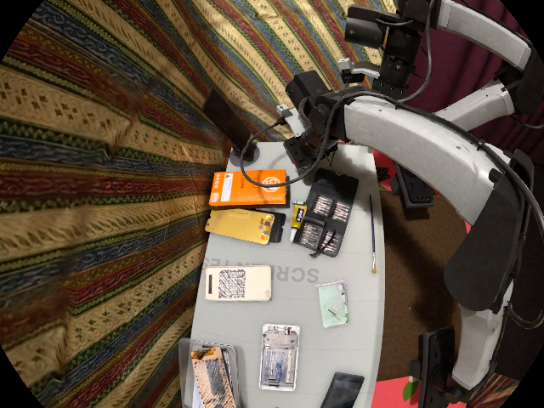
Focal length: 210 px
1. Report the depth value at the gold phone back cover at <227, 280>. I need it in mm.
Maybe 393 millimetres.
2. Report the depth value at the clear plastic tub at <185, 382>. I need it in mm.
Maybe 278 millimetres.
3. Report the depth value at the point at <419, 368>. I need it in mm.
Maybe 288 millimetres.
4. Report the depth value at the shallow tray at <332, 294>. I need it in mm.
Maybe 359 millimetres.
